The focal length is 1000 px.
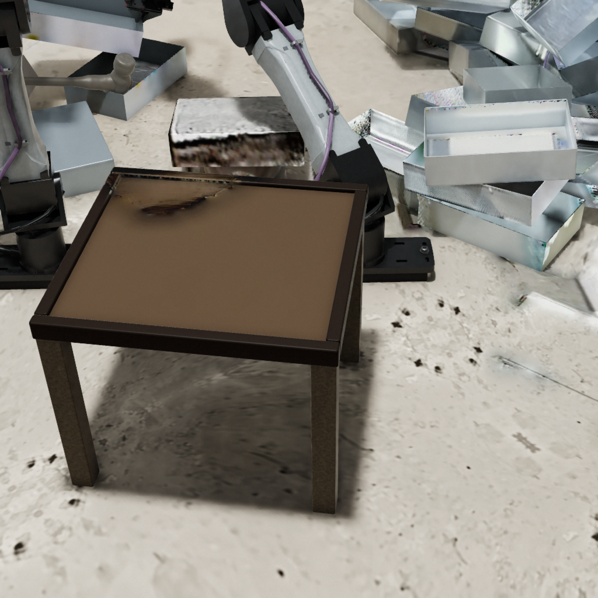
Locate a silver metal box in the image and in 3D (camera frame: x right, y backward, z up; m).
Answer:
(503, 151), at (0.289, -1.410, 0.208)

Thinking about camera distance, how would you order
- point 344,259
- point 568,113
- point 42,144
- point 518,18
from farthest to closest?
point 518,18 → point 568,113 → point 42,144 → point 344,259

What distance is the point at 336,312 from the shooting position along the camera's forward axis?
37.81 inches

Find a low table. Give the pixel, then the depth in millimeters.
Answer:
(239, 242), 1057 millimeters

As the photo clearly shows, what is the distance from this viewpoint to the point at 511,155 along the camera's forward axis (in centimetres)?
133.2

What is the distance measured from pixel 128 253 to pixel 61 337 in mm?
130

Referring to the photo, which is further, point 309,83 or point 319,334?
point 309,83

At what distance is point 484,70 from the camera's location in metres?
1.655

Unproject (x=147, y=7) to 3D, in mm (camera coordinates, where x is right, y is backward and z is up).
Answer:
(-251, -1656, 483)

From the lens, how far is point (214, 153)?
4.823 feet

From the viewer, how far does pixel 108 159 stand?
1.540 meters

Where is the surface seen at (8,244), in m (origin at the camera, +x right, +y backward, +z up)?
(-0.412, -1.414, 0.077)

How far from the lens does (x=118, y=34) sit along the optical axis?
1.670m

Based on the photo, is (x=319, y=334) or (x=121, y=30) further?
(x=121, y=30)

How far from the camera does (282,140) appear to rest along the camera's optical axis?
1.454 m

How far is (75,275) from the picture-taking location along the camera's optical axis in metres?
1.020

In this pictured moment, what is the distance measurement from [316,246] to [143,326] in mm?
211

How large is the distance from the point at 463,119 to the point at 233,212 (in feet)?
1.618

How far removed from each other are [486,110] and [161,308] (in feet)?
2.197
